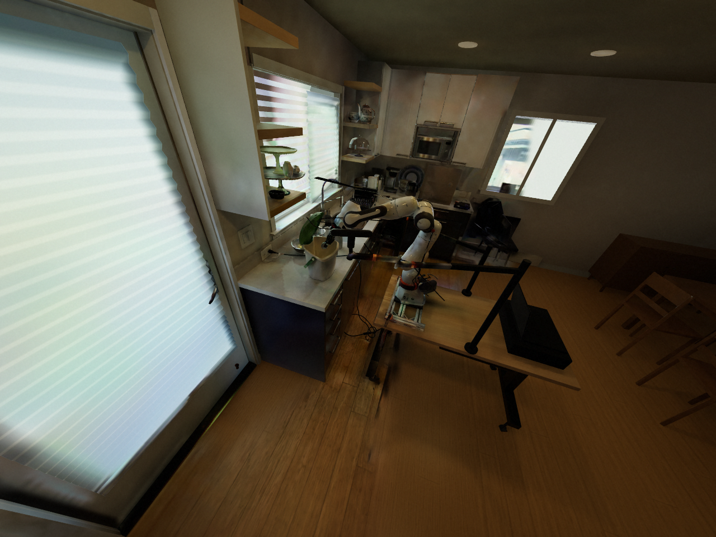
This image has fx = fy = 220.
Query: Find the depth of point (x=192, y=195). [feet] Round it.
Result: 4
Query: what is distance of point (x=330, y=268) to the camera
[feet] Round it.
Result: 5
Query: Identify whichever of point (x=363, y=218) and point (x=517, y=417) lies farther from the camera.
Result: point (x=517, y=417)
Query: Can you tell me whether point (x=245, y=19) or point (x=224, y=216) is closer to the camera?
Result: point (x=245, y=19)
